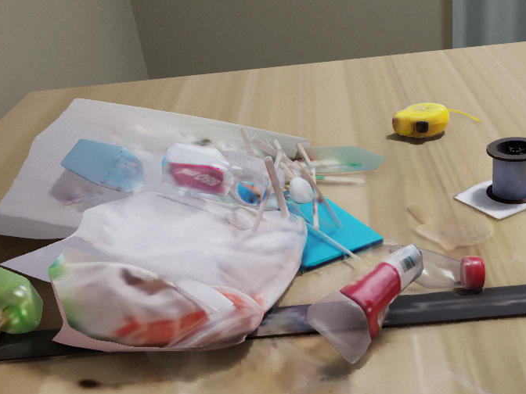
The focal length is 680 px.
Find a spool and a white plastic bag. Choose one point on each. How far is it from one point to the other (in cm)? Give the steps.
Spool: pixel (514, 190), depth ≈ 83.1 cm
White plastic bag: pixel (115, 231), depth ≈ 64.0 cm
Gap in the image plane ≈ 42.9 cm
Depth gap = 83.1 − 64.0 = 19.1 cm
Total distance = √(gap in the image plane² + depth gap²) = √(42.9² + 19.1²) = 47.0 cm
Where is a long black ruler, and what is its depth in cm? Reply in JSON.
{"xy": [434, 313], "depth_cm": 65.9}
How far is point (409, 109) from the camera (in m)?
1.043
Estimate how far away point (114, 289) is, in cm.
60.3
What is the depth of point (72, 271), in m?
0.625
